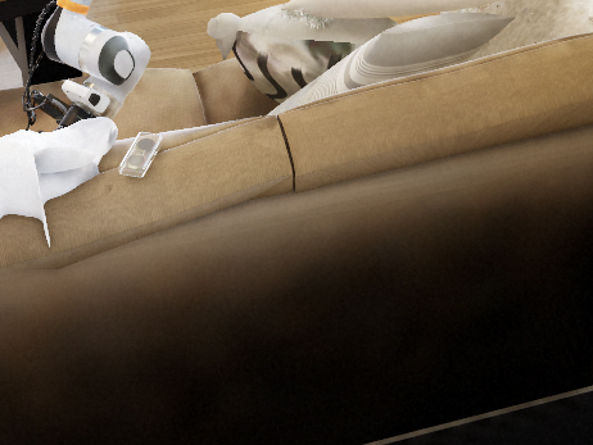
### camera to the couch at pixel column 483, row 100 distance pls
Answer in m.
4.02 m

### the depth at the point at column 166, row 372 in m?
4.12 m

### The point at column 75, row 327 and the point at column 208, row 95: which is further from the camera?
The point at column 208, row 95

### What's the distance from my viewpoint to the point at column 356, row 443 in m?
4.37 m

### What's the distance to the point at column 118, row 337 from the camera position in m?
4.04 m

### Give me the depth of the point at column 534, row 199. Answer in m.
4.14 m

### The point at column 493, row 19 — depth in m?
4.18 m

